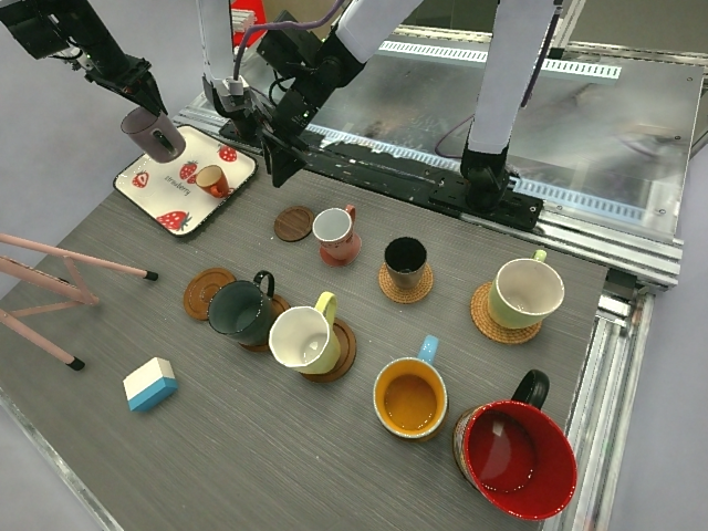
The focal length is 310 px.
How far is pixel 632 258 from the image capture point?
50.3 cm

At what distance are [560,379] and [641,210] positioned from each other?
0.344 meters

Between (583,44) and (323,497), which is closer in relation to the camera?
(323,497)

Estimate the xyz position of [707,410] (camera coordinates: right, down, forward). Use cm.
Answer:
(38.8, 16.0, 33.5)

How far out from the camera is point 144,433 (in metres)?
0.507

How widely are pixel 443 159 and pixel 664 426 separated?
0.551m

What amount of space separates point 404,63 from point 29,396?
1137 millimetres

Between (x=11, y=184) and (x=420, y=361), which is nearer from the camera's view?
(x=420, y=361)

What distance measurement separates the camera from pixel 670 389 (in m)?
0.398

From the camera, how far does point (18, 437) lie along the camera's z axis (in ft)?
1.815

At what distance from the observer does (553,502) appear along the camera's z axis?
300 millimetres

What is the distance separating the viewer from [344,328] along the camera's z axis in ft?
1.702

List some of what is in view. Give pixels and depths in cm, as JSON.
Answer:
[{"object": "dusty purple cup", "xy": [137, 126], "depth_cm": 66.5}, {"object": "blue cup", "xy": [398, 397], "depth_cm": 45.2}, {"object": "pink stand", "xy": [60, 284], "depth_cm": 56.1}, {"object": "pale green cup", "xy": [316, 353], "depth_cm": 50.1}, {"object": "light green cup", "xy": [519, 281], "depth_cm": 46.8}]

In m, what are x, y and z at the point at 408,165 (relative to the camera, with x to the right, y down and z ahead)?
(0.120, -0.220, 0.670)

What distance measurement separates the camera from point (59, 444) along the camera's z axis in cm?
52.3

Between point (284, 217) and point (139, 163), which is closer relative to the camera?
point (284, 217)

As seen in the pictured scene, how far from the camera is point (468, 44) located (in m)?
0.838

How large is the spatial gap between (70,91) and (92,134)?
9.7cm
